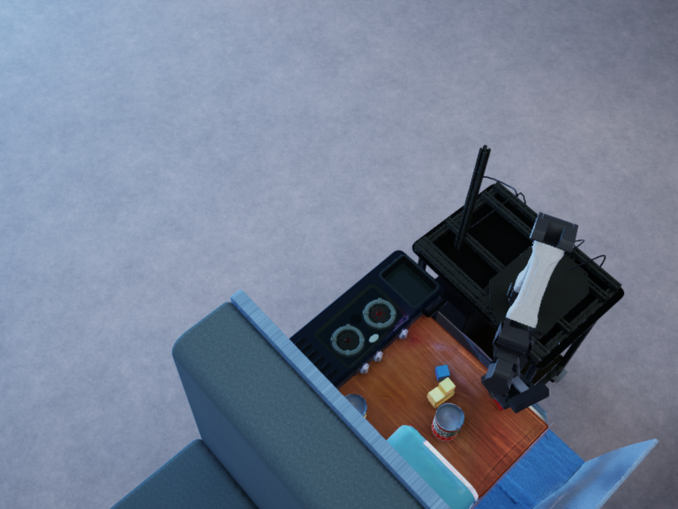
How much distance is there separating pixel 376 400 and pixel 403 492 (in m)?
0.420

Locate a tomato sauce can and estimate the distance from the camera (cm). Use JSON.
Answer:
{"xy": [450, 415], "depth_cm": 173.1}

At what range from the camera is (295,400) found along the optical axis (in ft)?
4.950

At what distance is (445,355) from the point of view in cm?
188.8

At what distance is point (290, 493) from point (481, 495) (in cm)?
50.6

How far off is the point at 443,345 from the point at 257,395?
23.26 inches

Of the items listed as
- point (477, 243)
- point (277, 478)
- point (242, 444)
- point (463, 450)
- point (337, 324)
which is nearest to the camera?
point (277, 478)

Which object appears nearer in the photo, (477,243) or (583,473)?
(583,473)

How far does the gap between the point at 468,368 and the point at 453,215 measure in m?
0.497

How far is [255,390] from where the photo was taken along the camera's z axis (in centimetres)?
152.0

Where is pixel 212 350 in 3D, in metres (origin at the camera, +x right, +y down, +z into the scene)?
(-0.271, 0.205, 1.566)

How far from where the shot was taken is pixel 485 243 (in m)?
2.103

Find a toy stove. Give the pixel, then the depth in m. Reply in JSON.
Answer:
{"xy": [372, 310], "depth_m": 1.907}

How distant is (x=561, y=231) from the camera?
5.305 feet

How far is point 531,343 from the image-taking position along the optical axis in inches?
62.91

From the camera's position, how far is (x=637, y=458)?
5.405ft

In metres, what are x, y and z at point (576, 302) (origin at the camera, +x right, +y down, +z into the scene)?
(0.630, 0.127, 1.940)

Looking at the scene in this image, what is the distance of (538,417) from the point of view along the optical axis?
180.4cm

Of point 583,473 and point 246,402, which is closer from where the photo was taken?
point 246,402
